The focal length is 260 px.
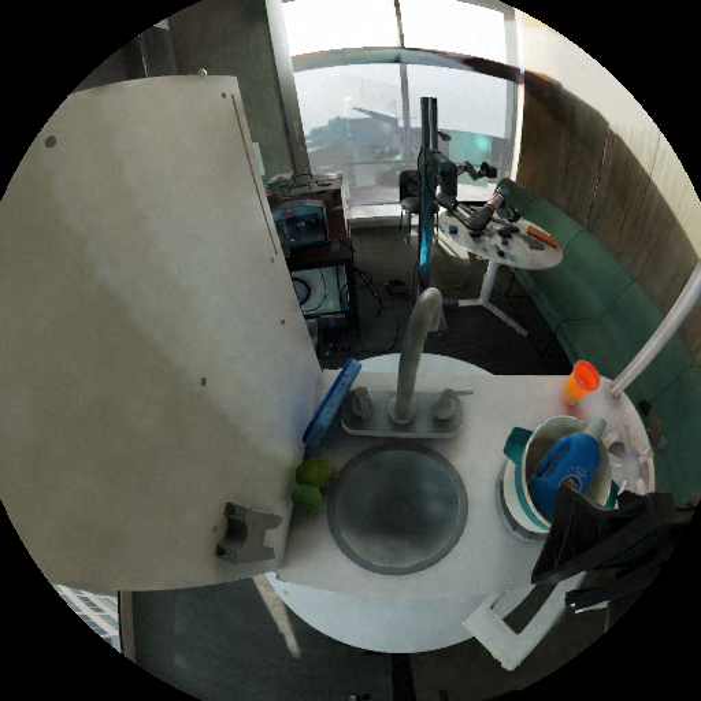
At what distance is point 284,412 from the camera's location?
0.256 metres

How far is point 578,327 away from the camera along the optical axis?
4.376ft

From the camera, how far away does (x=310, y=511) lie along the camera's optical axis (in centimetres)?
24.7

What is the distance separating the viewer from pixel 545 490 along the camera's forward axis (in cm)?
18.3

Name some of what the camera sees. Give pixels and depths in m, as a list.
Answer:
- sink basin (408, 485): 0.322 m
- orange cup (590, 382): 0.272 m
- blue sponge (338, 393): 0.297 m

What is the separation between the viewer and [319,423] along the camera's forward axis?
27.4cm

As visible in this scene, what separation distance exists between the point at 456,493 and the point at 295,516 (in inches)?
7.60

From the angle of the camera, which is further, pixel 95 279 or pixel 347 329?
pixel 347 329

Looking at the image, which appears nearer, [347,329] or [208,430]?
[208,430]

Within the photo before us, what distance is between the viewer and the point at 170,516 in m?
0.097

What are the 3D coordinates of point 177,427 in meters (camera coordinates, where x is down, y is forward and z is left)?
(0.041, 0.114, 0.092)

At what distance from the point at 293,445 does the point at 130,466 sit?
0.213 meters

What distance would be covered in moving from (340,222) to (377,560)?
57.45 inches

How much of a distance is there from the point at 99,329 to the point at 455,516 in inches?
13.77

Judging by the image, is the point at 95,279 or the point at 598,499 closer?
the point at 95,279

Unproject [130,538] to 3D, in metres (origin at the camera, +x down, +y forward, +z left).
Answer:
(0.087, 0.067, 0.101)

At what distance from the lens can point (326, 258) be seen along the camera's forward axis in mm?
1451

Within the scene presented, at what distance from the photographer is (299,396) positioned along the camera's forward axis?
0.980 feet
